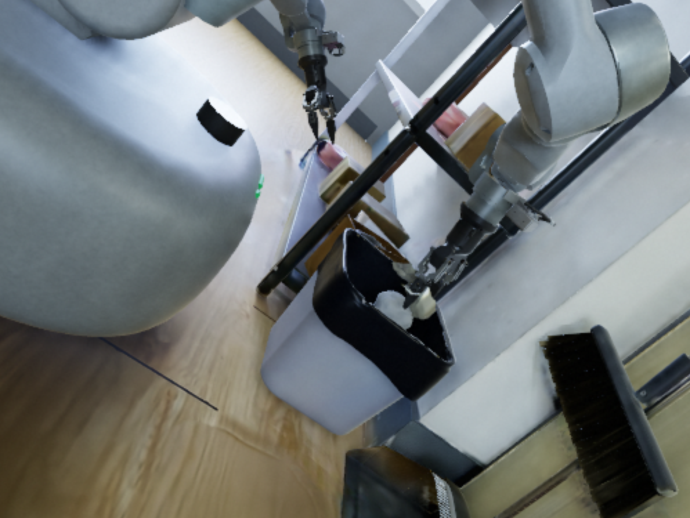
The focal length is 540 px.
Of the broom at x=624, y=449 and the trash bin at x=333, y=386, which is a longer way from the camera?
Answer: the trash bin
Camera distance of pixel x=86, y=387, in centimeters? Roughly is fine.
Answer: about 63 cm
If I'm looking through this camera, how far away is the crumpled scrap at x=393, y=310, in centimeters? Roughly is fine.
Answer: about 89 cm
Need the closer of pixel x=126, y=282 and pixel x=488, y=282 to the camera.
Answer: pixel x=126, y=282
